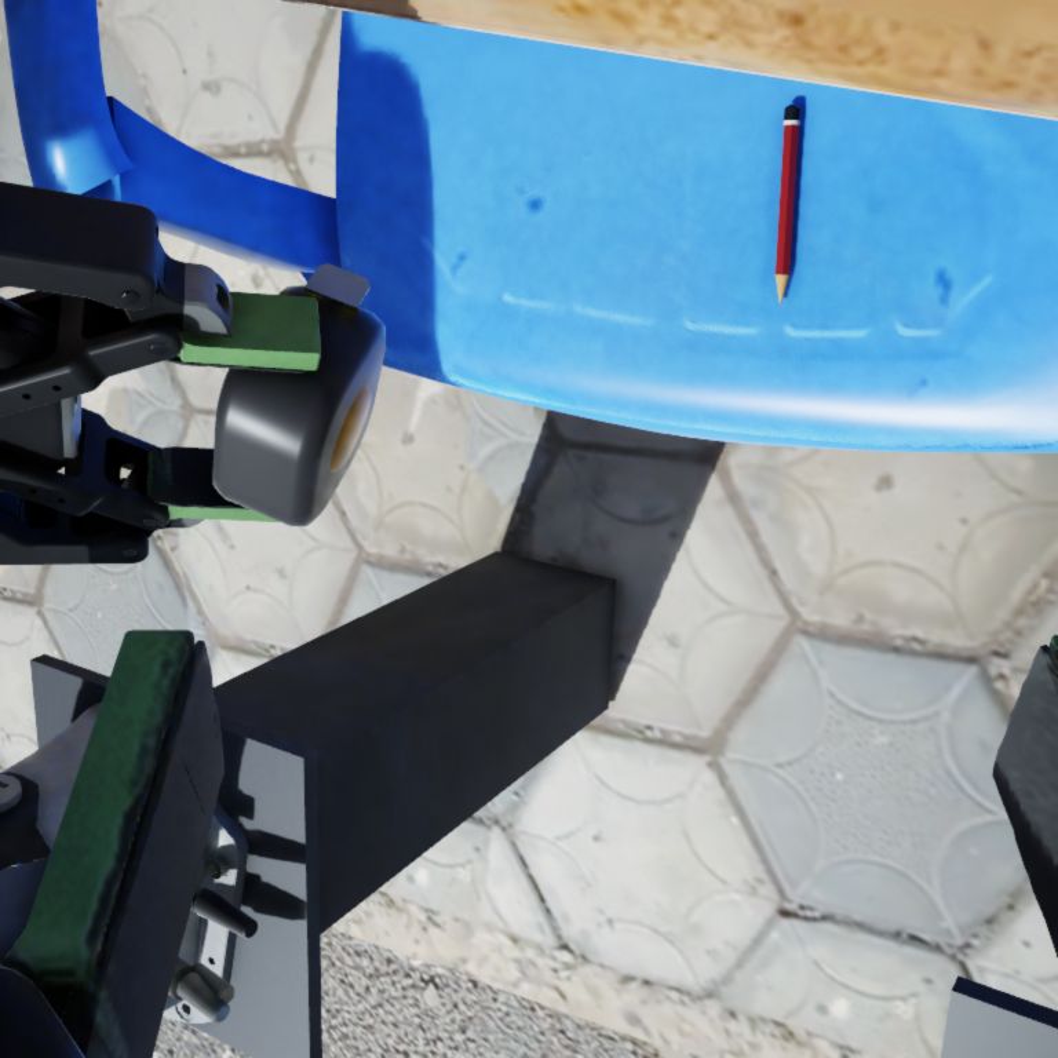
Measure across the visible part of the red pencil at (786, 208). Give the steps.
True size: about 9.1 cm
Edge pixels: (781, 302), (792, 104)
Apparent size = sqrt((792 - 781)^2 + (302 - 104)^2) = 198 px
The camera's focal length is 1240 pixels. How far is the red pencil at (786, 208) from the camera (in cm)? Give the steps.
Distance = focal length * true size / apparent size = 1240 * 9.1 / 198 = 57.0 cm
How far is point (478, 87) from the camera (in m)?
0.662
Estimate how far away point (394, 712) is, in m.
0.890
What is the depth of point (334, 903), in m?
0.868
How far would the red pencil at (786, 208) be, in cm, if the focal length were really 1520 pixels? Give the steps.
Distance = focal length * true size / apparent size = 1520 * 9.1 / 198 = 69.9 cm
